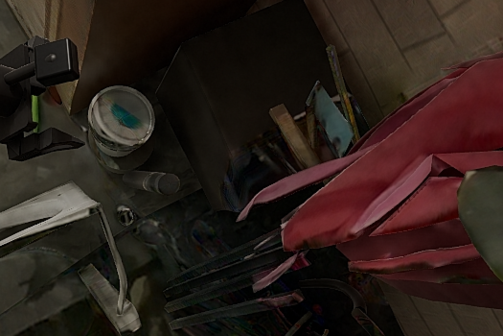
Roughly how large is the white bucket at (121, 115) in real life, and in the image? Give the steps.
True size ≈ 14.0 cm
Opposite edges: (105, 88), (135, 149)
Size in pixels = sqrt((135 - 105)^2 + (149 - 88)^2) = 68 px
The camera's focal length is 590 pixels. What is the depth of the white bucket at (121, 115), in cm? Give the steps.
Depth = focal length * true size / size in pixels = 590 * 14.0 / 68 = 121.5 cm
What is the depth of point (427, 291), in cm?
75.8
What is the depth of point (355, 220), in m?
0.787
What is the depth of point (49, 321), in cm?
149.4
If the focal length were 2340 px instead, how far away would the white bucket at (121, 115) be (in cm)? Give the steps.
Depth = focal length * true size / size in pixels = 2340 * 14.0 / 68 = 481.8 cm
